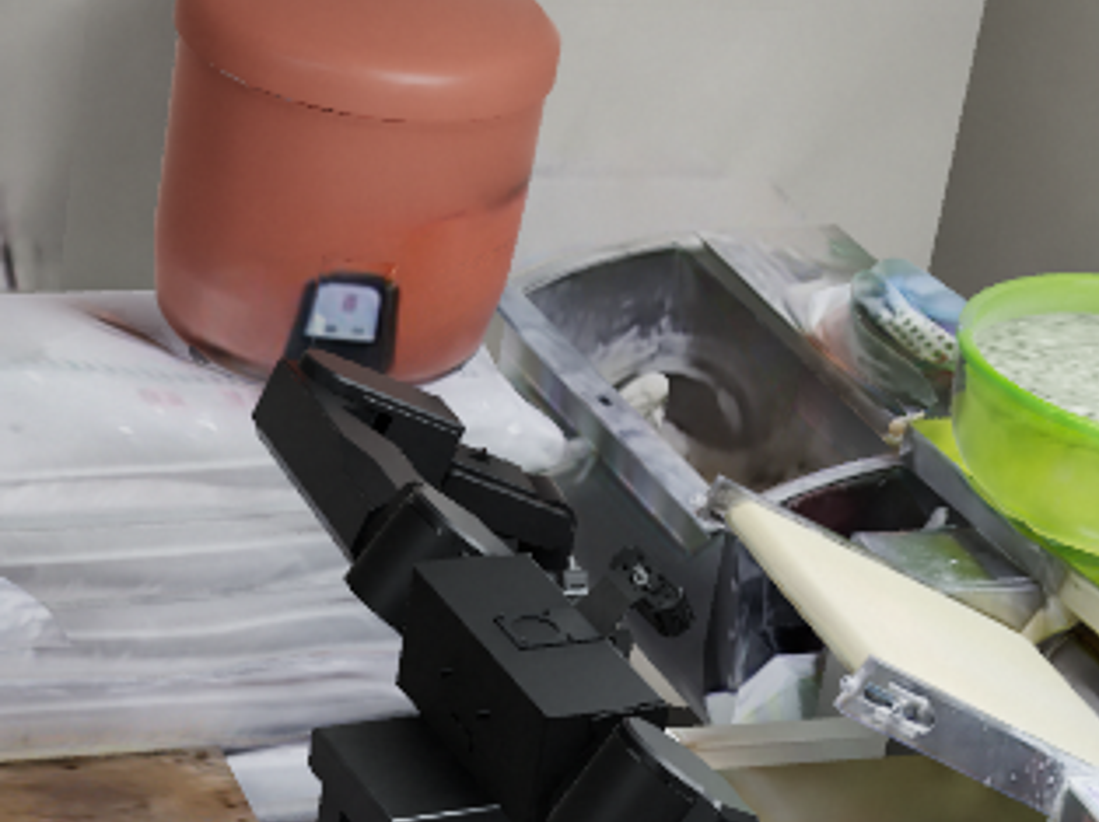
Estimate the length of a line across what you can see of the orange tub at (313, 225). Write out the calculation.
Actual size ≈ 39.7 cm
Edge pixels: (164, 143), (531, 175)
Size in the image = √((531 - 164)² + (175 - 143)²) = 368 px
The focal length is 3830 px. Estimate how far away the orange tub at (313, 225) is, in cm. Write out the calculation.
Distance = focal length · actual size / size in the image = 3830 · 39.7 / 368 = 413.2 cm
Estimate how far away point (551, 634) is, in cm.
317.1
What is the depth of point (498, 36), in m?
4.118
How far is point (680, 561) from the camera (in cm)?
418.7
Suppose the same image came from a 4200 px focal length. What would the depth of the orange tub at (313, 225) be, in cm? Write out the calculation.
Distance = focal length · actual size / size in the image = 4200 · 39.7 / 368 = 453.1 cm
